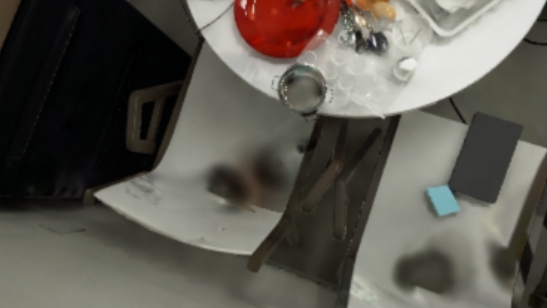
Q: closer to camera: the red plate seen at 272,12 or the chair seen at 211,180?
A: The red plate is the nearer one.
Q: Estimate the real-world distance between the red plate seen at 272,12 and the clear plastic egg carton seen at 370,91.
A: Estimated: 31 centimeters.
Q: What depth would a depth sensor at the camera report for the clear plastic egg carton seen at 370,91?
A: Its depth is about 102 centimeters.
